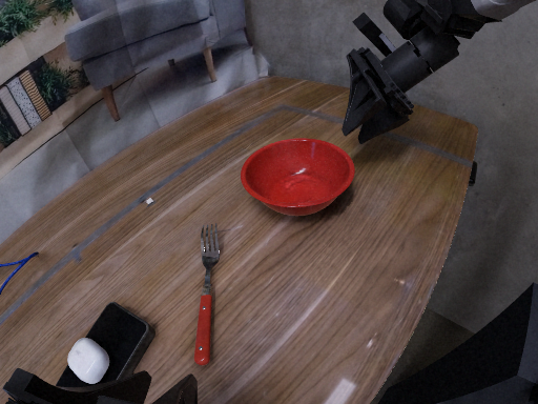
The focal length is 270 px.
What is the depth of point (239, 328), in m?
0.267
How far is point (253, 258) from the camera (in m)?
0.336
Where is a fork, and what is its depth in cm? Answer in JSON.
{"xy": [203, 355], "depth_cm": 23.6}
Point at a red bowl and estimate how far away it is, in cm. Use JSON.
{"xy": [310, 185], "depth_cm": 41.9}
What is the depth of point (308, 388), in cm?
21.0
